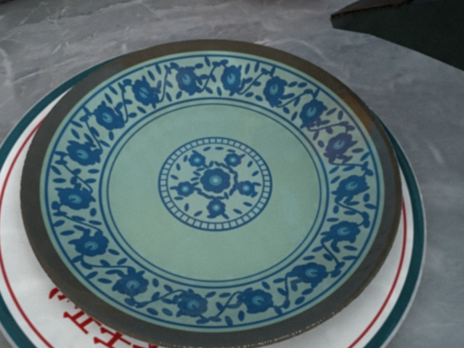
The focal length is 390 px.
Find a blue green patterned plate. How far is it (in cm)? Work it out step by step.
Pixel: (190, 219)
Endpoints: (20, 195), (402, 195)
Size in the image = 402 − 20 = 382 px
Actual size ≈ 14.3 cm
Distance = focal length × actual size / size in the image = 390 × 14.3 / 382 = 14.6 cm
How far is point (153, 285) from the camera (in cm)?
13.8
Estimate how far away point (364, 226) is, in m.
0.146
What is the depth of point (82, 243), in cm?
14.0
